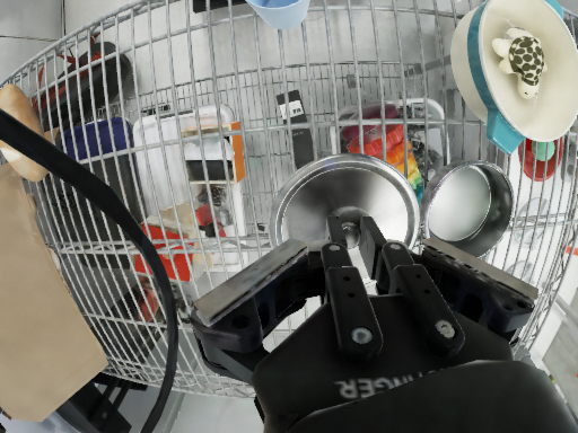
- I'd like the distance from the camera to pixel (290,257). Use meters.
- 0.108 m.
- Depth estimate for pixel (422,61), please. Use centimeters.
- Looks like 19.3 cm.
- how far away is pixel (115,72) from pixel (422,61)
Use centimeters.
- Straight line: 92.1 cm.
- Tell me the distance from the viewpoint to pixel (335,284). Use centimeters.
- Roughly 9.1 cm.
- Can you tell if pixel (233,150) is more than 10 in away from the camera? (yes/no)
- yes
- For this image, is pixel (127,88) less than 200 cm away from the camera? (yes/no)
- yes
